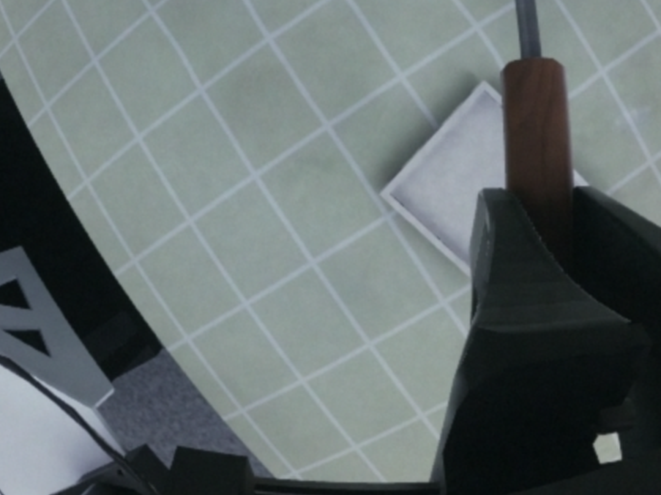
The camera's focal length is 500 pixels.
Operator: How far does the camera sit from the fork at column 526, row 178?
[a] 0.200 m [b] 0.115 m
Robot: [b]
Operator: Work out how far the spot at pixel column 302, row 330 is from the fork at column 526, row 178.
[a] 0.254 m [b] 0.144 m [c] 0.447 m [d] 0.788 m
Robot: [b]
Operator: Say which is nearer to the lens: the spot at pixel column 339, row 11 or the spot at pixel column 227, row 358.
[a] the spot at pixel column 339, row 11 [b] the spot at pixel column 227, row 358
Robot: [a]
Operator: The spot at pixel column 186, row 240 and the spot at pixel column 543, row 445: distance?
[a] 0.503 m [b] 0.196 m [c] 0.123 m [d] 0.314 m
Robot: [b]
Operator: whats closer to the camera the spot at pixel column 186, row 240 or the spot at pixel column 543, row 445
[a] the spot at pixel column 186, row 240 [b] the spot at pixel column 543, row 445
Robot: [b]
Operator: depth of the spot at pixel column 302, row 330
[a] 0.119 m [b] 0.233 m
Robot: [b]
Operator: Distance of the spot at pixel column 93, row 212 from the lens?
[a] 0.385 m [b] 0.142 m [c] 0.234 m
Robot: [c]
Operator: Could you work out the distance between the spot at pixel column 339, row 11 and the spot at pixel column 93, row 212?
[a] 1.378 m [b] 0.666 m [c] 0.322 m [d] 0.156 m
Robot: [d]
